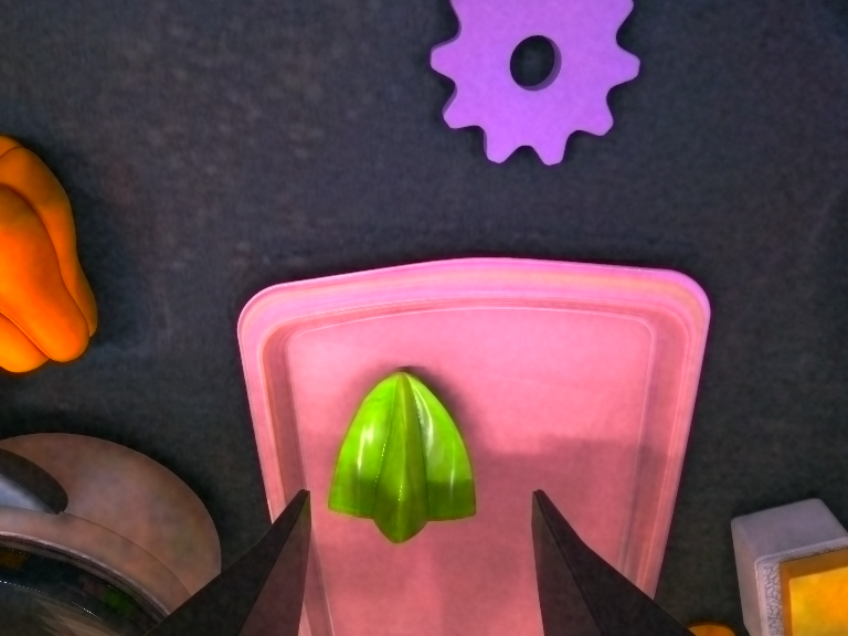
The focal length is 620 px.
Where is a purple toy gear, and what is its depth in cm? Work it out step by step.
Location: (574, 102)
Edge pixels: (454, 82), (623, 82)
Span in pixels = 623 - 454 = 169 px
Real span: about 4.4 cm
Depth = focal length * real span / span in pixels = 620 * 4.4 / 169 = 16.1 cm
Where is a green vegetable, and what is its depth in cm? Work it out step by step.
Location: (420, 451)
Edge pixels: (347, 430), (475, 497)
Span in pixels = sqrt((475 - 347)^2 + (497 - 430)^2) = 144 px
Real span: about 4.7 cm
Depth = focal length * real span / span in pixels = 620 * 4.7 / 144 = 20.2 cm
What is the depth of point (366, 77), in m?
0.169
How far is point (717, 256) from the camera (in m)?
0.196
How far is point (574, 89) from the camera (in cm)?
16.2
